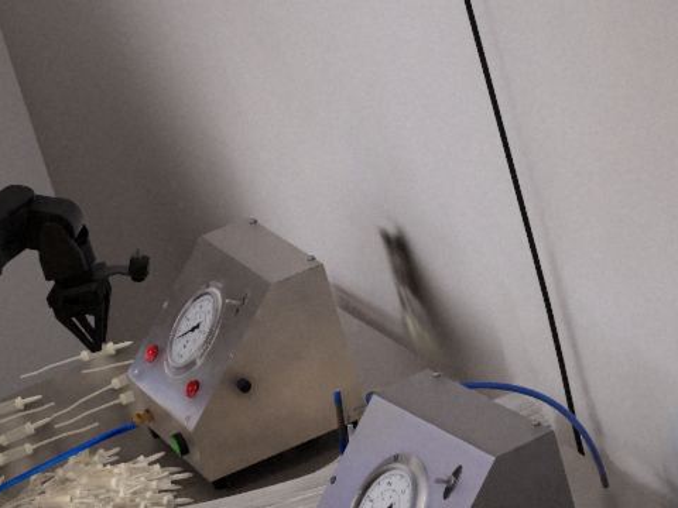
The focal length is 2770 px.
Distance of the steel air tester at pixel column 278, row 333 from camera < 500 centimeters?
yes
Figure out whether the blue air hose at pixel column 27, row 476 or point column 420, row 440 is nearer the camera.
point column 420, row 440
Tell me the distance between the steel air tester at pixel column 278, row 333 and point column 146, row 474. Answer in centimetres.
24 centimeters
